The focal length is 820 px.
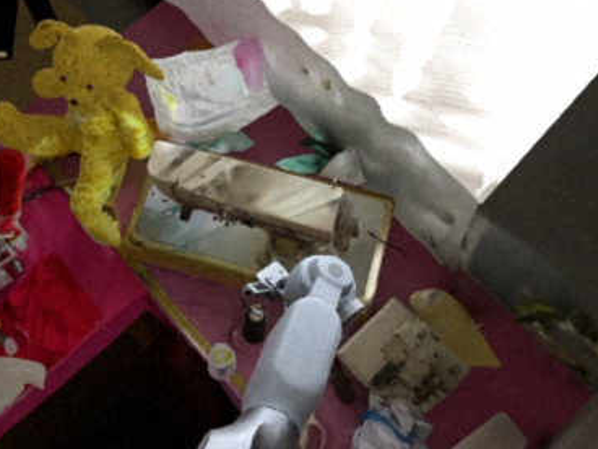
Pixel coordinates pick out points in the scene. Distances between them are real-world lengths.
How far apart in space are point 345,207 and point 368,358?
30.2cm

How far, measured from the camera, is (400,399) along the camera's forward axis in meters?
1.505

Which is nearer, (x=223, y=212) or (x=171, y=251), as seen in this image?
(x=223, y=212)

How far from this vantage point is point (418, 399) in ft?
4.750

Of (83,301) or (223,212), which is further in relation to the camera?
(83,301)

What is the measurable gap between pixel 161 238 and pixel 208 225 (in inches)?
3.79

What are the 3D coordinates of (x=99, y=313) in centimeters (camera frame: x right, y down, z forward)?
(-39.8, 17.8, 161.0)

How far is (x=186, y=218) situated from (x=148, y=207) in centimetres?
15.8

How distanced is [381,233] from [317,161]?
19.5 cm

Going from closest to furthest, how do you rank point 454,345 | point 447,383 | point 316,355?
1. point 316,355
2. point 447,383
3. point 454,345

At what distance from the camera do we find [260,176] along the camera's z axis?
55.96 inches

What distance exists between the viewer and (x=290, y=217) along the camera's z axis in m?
1.401

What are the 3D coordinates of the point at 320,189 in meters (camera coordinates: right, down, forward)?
(0.037, -0.061, 1.420)

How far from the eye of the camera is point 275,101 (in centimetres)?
168.6

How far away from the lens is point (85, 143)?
1.597m

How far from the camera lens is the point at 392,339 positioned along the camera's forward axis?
4.730ft

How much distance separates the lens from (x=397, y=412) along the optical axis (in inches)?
58.97
